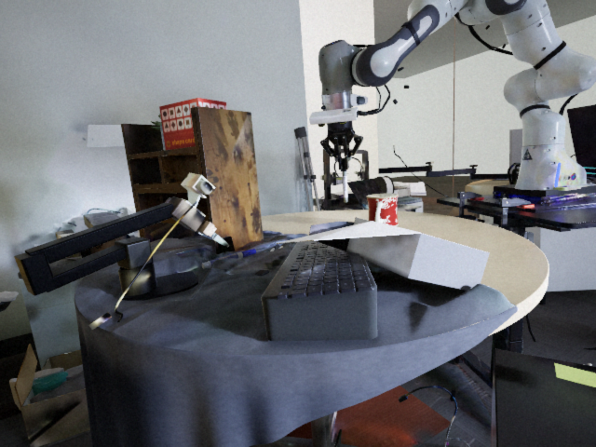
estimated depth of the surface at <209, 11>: 2.1 m
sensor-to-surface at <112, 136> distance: 1.9 m
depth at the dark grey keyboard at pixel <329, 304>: 0.4 m
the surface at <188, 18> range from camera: 2.1 m
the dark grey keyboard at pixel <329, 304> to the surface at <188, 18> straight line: 2.3 m
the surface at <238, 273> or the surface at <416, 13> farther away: The surface at <416, 13>
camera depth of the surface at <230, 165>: 0.8 m
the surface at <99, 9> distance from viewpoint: 1.8 m
